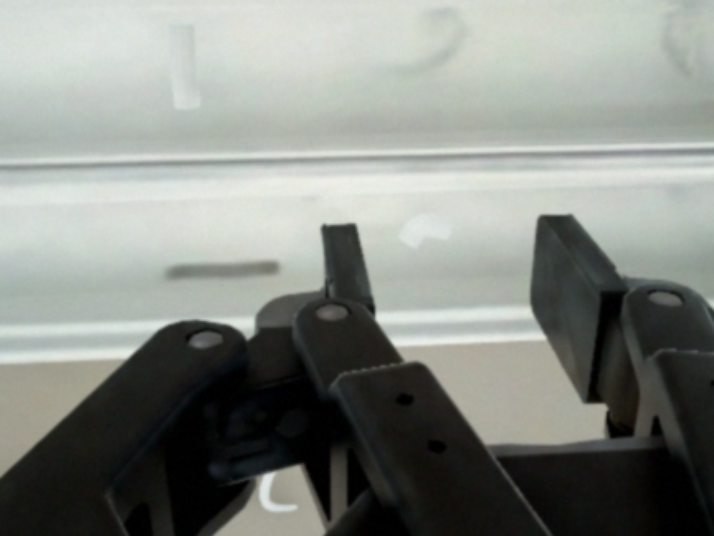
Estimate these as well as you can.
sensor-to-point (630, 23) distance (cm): 20.0
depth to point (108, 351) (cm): 20.0
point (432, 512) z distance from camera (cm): 7.6
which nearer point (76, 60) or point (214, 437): point (214, 437)
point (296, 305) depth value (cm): 13.4
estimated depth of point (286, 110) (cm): 20.1
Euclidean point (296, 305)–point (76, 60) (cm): 9.8
